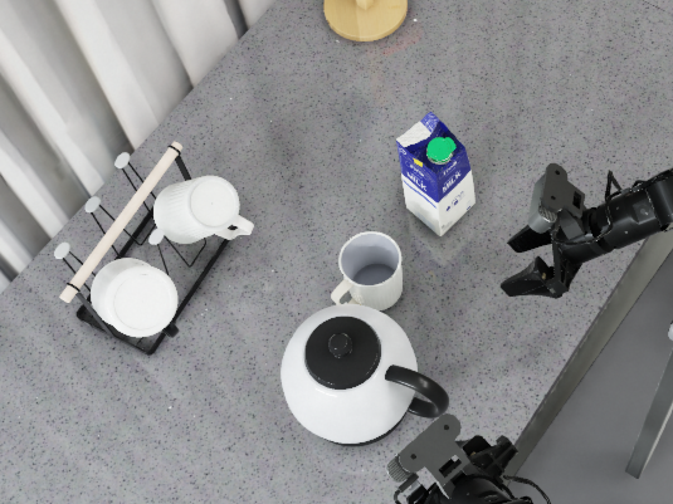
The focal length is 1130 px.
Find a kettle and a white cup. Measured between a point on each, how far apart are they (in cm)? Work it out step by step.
Kettle: pixel (365, 401), depth ≈ 136.2 cm
White cup: pixel (371, 287), depth ≈ 148.3 cm
Gap in the image plane ≈ 12.6 cm
Depth gap = 148.3 − 136.2 = 12.1 cm
Total distance = √(gap in the image plane² + depth gap²) = √(12.6² + 12.1²) = 17.5 cm
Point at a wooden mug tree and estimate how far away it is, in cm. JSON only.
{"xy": [378, 1], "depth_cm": 181.2}
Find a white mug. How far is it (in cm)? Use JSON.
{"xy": [135, 293], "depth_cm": 142.6}
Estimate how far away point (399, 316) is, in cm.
156.7
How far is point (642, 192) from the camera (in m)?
1.270
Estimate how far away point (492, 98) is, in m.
1.738
